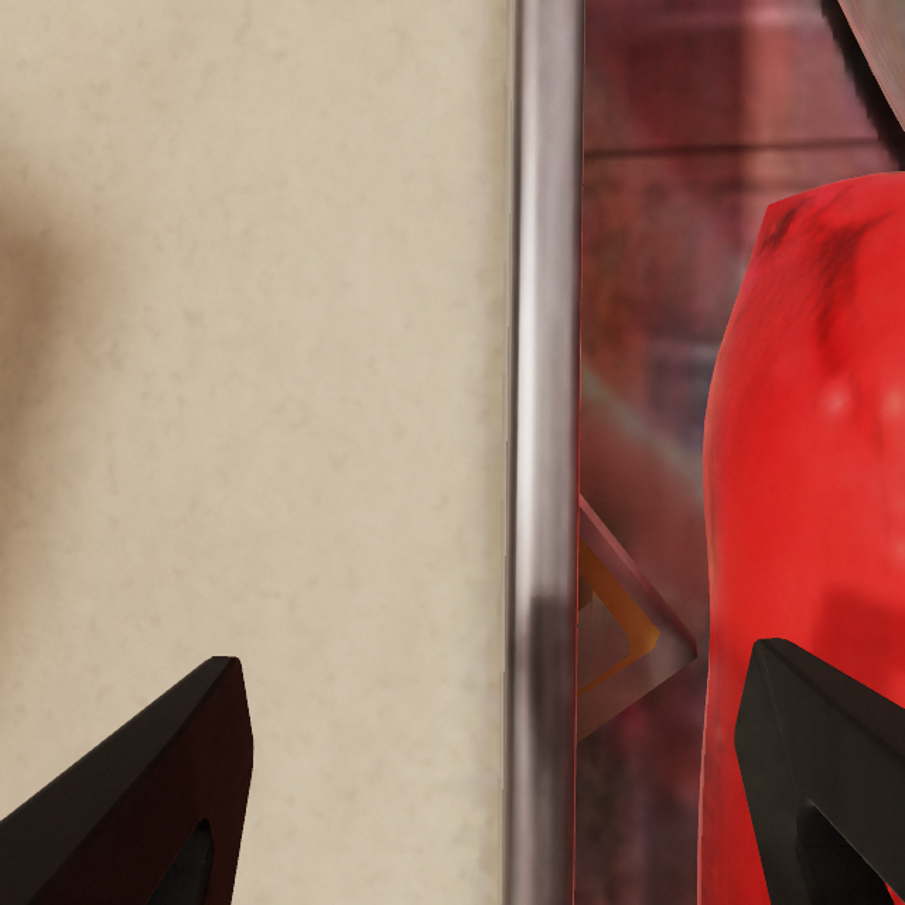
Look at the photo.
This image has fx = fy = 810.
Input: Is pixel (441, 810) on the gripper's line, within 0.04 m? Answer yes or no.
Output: No
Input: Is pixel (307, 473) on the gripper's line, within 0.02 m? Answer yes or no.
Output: No
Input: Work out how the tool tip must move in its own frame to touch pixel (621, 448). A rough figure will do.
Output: Right 6 cm, down 9 cm, forward 23 cm
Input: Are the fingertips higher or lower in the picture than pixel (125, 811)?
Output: Higher
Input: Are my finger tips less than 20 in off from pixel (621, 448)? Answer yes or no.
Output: Yes
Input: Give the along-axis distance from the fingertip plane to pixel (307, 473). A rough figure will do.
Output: 10 cm
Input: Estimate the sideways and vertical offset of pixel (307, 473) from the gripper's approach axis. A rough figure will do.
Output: Left 4 cm, down 3 cm
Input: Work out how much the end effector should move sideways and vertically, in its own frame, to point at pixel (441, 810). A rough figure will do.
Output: Left 1 cm, down 9 cm
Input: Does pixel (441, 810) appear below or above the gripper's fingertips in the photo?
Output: Below
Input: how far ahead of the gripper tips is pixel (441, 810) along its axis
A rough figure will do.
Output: 6 cm
